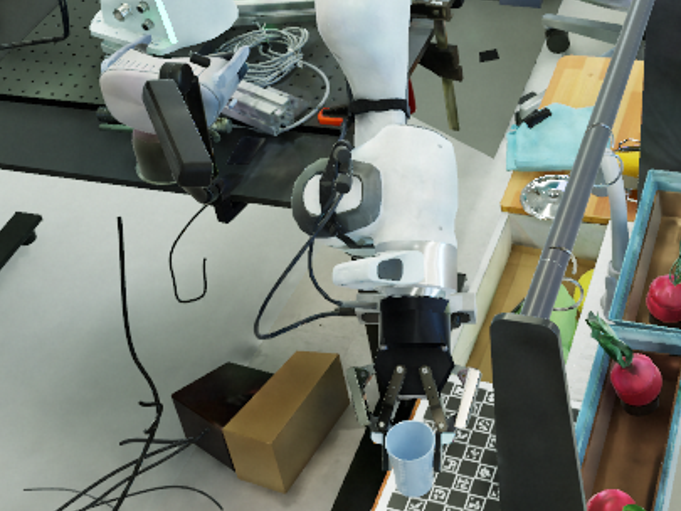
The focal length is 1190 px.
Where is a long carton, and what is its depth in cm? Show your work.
Position in the image: (256, 437)
Opposite edges: (241, 480), (331, 353)
Size in pixels = sqrt((331 - 241)^2 + (480 - 353)^2) = 156 px
Real size: about 26.4 cm
Distance from the camera = focal length * real size / size in pixels = 1190 * 26.4 / 156 = 201.4 cm
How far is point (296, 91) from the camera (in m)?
1.693
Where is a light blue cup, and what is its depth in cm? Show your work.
Position in the image: (411, 469)
Opposite edges: (410, 420), (410, 497)
Size in pixels = 497 - 420 = 77 px
Real size: about 7.7 cm
Distance from the camera = focal length * real size / size in pixels = 1190 * 7.7 / 77 = 119.0 cm
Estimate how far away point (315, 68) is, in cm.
172.8
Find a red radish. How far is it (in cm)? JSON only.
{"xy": [663, 296], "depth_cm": 132.0}
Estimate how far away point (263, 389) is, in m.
2.061
